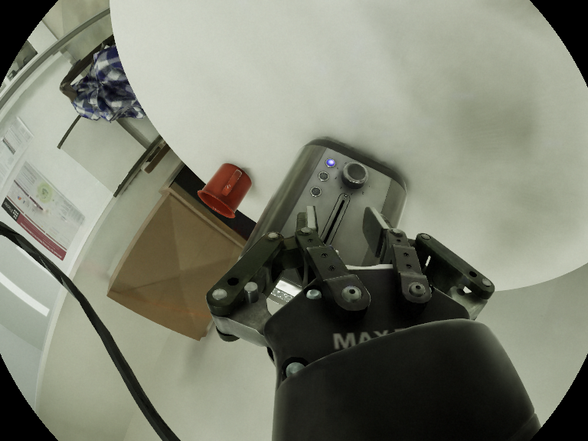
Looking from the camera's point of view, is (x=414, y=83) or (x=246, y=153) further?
(x=246, y=153)

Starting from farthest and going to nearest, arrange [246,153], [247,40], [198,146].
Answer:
1. [198,146]
2. [246,153]
3. [247,40]

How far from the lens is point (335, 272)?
86 millimetres

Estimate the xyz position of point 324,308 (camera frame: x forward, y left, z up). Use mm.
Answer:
(76, -11, -32)

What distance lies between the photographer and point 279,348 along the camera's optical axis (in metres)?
0.061

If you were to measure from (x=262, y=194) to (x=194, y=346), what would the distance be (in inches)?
39.76

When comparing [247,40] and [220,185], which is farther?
[220,185]

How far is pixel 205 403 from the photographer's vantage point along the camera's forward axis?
726mm

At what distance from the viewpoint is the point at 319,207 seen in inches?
8.36

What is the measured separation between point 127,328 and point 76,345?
38.8 cm

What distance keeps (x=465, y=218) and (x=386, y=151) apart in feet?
0.494

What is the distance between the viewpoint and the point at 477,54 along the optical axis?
0.296 feet

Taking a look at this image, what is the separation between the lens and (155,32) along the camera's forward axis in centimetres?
18.3

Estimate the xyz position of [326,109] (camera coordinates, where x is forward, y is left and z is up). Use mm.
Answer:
(219, -35, 120)

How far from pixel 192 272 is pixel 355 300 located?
3.401 feet

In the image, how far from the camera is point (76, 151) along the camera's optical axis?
0.688 m

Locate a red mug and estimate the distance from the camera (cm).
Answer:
(225, 194), 39.1 cm

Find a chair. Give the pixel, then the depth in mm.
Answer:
(115, 160), 853 mm

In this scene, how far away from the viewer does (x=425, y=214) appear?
0.927 feet
